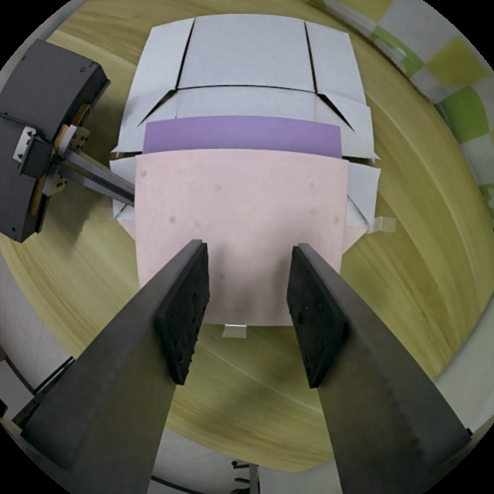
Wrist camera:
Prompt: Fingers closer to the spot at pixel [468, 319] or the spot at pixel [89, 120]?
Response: spot at pixel [89, 120]

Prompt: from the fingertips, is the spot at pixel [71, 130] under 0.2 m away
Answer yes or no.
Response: Yes

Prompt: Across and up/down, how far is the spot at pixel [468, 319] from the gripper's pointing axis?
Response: Right by 0.386 m; down by 0.148 m

